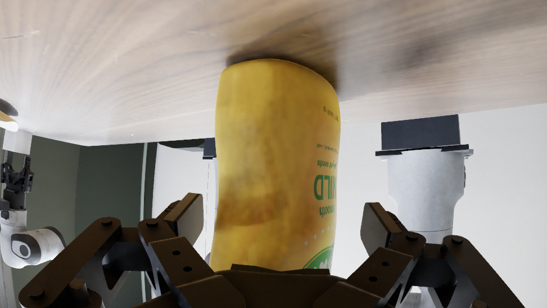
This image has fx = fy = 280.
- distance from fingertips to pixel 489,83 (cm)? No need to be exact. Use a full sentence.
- The distance separating pixel 489,83 from the fingertips is 15cm.
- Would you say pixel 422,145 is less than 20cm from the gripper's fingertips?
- No.
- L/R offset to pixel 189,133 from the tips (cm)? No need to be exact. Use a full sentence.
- Centering the tool tip on pixel 189,133 calls for a sideways translation of 13cm left.
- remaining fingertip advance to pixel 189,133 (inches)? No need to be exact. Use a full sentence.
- Projected onto the approach axis, the distance from the fingertips to pixel 189,133 comes to 9in.
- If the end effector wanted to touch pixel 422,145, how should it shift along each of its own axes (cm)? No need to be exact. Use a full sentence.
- Measured from the fingertips in the tool frame, pixel 422,145 lies 23cm right, 2cm down and 29cm forward.
